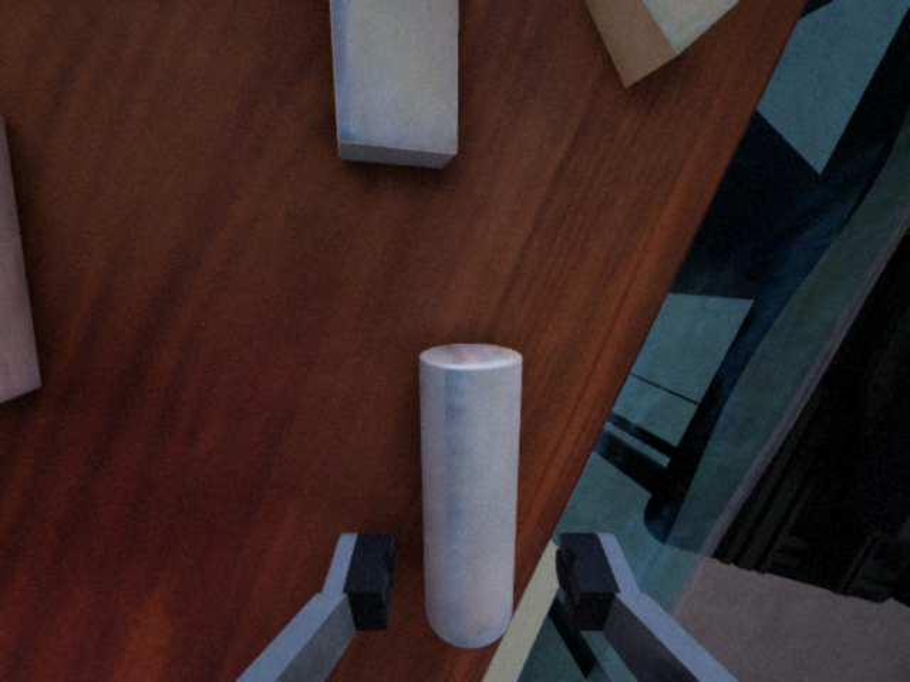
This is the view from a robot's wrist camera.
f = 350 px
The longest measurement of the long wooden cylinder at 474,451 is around 91 millimeters.
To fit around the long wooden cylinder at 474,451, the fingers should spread 28 millimeters.
